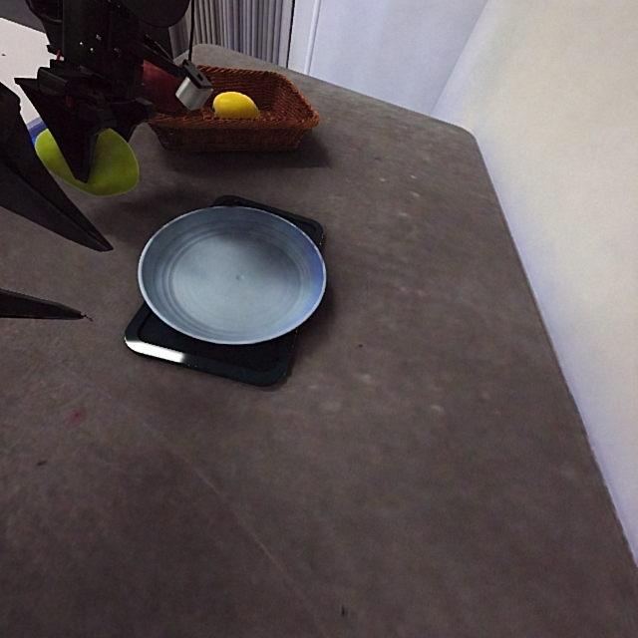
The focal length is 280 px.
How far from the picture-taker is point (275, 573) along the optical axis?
21.1 centimetres

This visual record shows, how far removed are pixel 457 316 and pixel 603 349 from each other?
169mm

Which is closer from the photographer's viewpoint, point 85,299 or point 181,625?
point 181,625

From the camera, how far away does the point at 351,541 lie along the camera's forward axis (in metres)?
0.231

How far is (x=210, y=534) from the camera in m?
0.215

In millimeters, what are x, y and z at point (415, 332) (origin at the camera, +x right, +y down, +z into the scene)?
(125, 17, 365)

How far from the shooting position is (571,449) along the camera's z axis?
12.67 inches

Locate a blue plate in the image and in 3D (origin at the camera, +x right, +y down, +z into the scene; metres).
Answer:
(243, 263), at (-0.093, -0.068, 0.346)

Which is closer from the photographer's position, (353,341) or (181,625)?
(181,625)

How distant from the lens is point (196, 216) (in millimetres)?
346

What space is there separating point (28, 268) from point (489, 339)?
555 mm

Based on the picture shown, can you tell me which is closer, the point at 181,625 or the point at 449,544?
the point at 181,625

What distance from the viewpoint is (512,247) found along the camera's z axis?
0.524m

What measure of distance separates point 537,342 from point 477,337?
0.101m

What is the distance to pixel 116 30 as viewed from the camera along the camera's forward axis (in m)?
0.238

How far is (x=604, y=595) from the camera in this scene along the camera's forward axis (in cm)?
25.0

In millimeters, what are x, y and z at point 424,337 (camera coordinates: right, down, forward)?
(136, 24, 363)

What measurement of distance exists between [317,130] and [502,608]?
76.3cm
